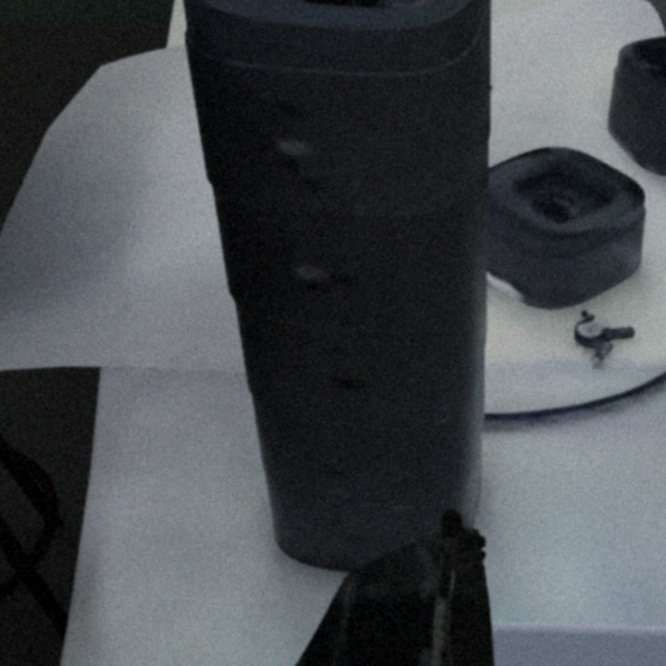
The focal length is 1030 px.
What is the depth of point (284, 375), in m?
0.331
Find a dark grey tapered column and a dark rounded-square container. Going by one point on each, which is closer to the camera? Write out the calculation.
Dark grey tapered column: pixel (405, 469), depth ≈ 35.4 cm
Dark rounded-square container: pixel (291, 13), depth ≈ 25.5 cm
Compare the depths: 25.5 < 35.4
Closer: dark rounded-square container
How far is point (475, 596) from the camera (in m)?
0.077
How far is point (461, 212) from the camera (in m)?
0.296
